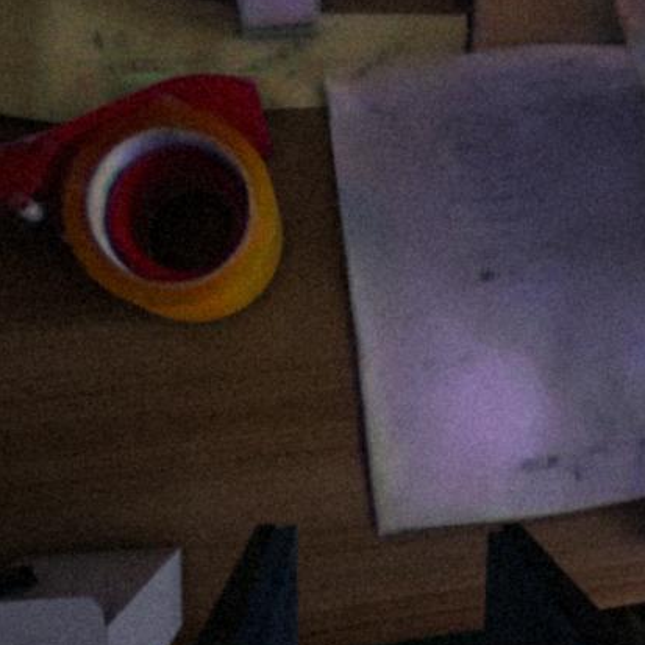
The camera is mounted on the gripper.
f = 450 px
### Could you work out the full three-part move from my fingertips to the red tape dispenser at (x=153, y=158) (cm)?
12.3 cm left, 14.1 cm up, 20.0 cm forward

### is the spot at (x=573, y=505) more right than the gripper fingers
yes

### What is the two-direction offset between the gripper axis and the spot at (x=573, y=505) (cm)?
14.2 cm right, 7.6 cm down

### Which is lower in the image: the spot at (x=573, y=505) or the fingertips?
the fingertips

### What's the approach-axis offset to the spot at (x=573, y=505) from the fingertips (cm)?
20.5 cm

